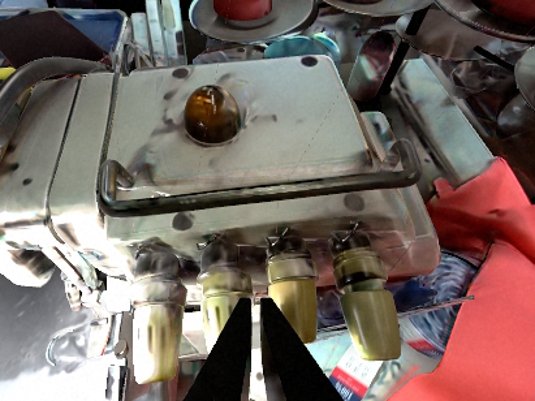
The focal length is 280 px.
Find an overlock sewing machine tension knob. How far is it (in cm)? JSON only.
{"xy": [152, 335], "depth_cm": 10.3}
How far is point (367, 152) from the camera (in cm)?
12.0
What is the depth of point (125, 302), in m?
0.140
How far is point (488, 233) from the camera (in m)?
0.286
